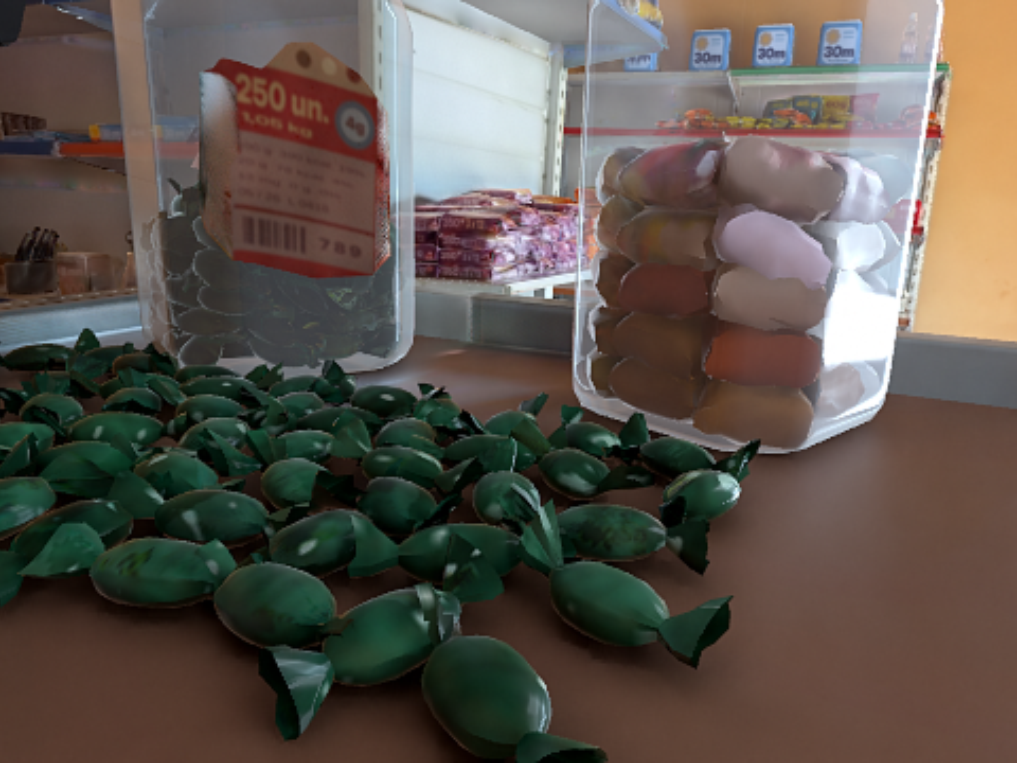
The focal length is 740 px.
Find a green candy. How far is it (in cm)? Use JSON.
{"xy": [494, 696], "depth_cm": 11.0}
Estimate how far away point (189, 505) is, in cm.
17.1
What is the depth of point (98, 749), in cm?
11.2
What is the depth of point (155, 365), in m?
0.30
